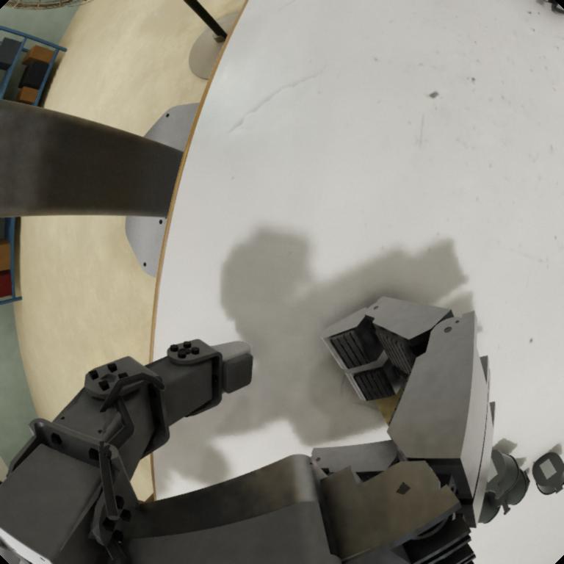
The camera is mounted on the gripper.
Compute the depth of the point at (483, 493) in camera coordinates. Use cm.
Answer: 5.3 cm.
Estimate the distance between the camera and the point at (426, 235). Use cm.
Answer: 13.5 cm.
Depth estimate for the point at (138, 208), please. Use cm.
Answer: 40.5 cm.
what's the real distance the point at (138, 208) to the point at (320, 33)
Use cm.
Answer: 39.0 cm.
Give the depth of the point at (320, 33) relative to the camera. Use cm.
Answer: 12.8 cm.
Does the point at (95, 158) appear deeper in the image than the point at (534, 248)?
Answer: Yep.
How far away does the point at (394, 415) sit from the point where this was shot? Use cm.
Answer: 6.1 cm.
